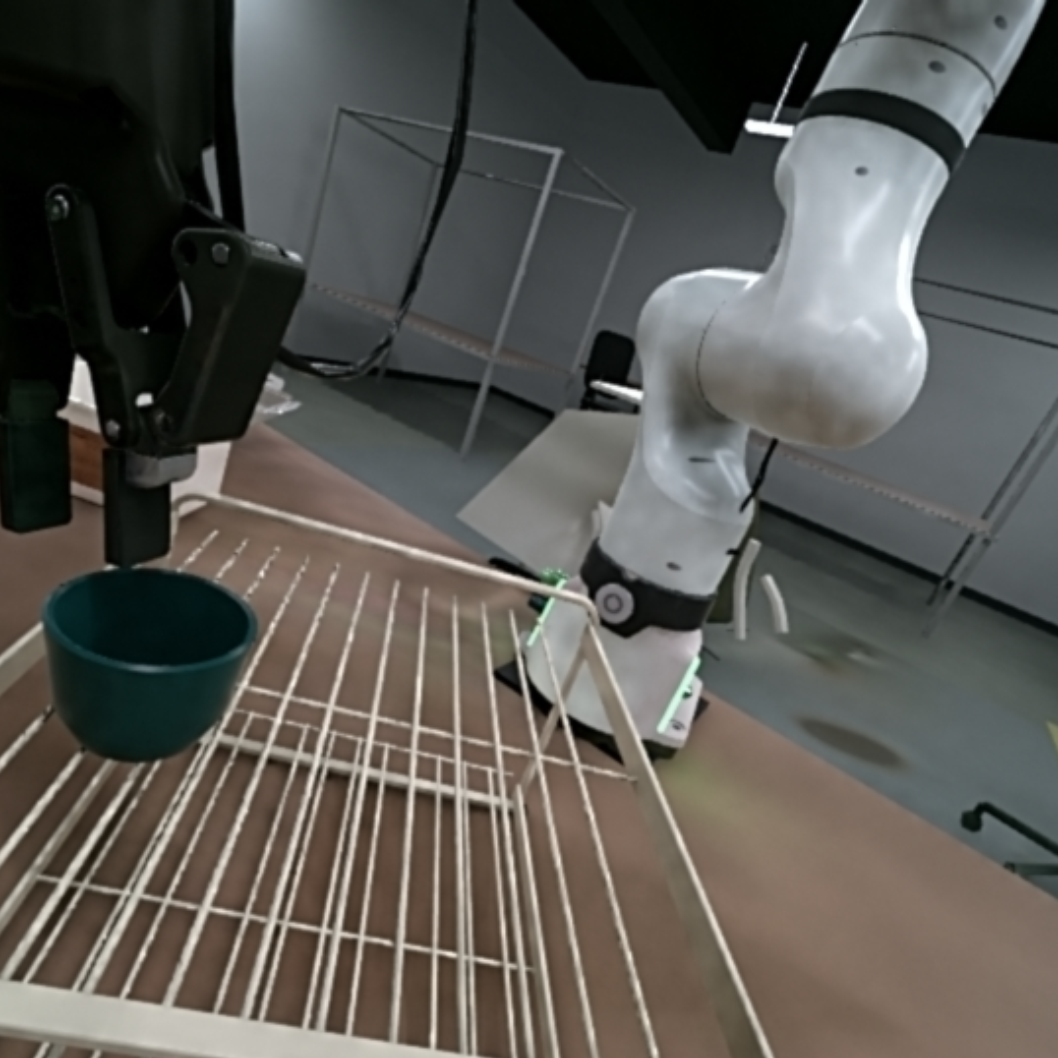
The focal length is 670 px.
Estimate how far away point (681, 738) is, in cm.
60.1
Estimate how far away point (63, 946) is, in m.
0.31
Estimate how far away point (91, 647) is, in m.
0.24
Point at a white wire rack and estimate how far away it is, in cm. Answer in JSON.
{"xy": [254, 1045], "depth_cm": 13.6}
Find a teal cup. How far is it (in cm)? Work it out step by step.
Location: (124, 644)
Opposite edges: (149, 568), (149, 762)
Span in the image = 762 - 568 = 194 px
True span: about 7.0 cm
Distance from the camera = focal length * true span / span in the image = 670 * 7.0 / 194 = 24.2 cm
